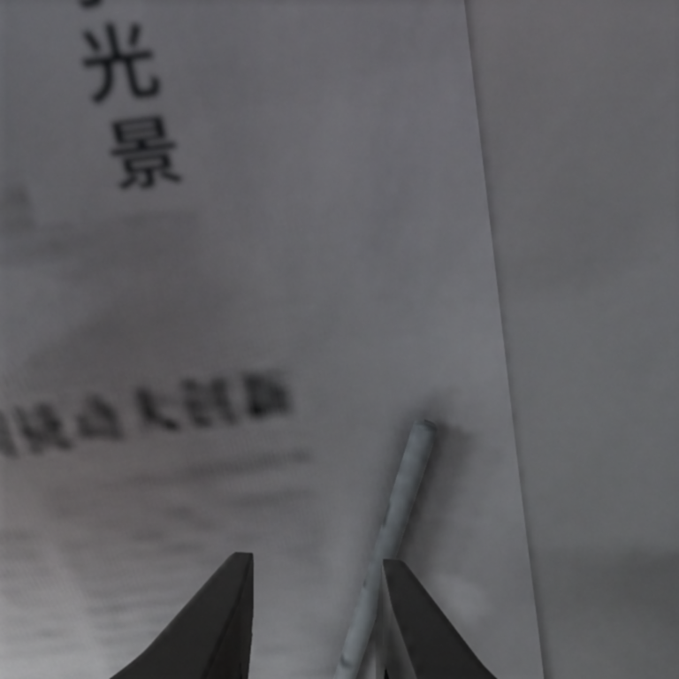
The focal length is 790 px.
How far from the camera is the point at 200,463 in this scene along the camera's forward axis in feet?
0.48

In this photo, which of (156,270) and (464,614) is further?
(464,614)

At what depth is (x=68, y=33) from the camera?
4.58 inches

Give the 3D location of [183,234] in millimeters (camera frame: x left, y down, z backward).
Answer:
(25, -17, -129)

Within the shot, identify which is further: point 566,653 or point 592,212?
point 566,653

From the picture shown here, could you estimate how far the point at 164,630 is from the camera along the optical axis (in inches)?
3.33

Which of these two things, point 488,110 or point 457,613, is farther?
point 457,613

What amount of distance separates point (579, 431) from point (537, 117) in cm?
5.8

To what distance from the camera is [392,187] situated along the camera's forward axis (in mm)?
126

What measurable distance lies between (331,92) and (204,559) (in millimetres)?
93

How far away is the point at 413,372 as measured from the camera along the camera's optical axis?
0.14 m

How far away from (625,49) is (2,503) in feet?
0.44

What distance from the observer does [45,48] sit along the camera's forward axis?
117 millimetres

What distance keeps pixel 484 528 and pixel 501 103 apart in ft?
0.26

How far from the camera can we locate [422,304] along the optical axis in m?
0.14

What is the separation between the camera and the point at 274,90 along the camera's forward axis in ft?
0.39

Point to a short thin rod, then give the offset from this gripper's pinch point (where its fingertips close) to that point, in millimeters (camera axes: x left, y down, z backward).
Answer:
(410,468), offset (-16, -13, -26)

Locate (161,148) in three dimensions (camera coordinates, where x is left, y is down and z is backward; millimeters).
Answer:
(28, -30, -123)
